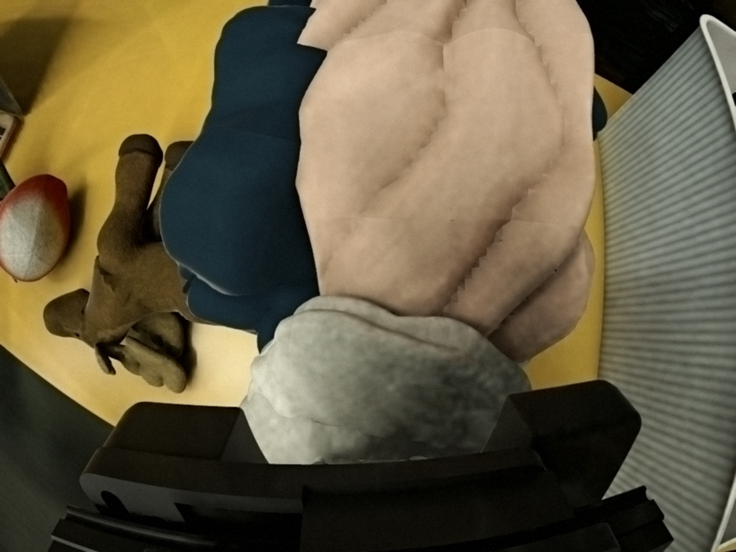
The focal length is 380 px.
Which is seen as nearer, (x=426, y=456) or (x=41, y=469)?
(x=426, y=456)

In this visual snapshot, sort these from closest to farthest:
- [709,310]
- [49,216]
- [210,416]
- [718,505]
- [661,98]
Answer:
[210,416] < [718,505] < [709,310] < [661,98] < [49,216]

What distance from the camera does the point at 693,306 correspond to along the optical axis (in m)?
0.163

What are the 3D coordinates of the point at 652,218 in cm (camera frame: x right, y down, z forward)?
(19.6, -3.9, 20.9)

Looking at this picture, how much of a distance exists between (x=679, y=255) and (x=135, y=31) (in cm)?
52.2

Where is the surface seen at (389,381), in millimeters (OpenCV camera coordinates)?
(7, 33, 117)

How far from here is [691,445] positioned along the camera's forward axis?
14.3 centimetres

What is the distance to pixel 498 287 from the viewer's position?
0.415ft

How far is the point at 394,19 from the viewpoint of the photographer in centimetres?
12.8

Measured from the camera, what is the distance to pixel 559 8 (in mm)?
111

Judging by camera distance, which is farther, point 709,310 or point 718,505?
point 709,310

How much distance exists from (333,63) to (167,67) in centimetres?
27.1

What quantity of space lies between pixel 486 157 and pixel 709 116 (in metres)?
0.171

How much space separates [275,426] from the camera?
0.452ft

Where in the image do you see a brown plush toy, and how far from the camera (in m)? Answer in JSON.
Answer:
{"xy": [131, 255], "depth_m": 0.203}

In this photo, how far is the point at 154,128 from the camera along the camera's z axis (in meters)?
0.283

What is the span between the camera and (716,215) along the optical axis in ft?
0.482

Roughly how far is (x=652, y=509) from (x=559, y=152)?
4.70 inches
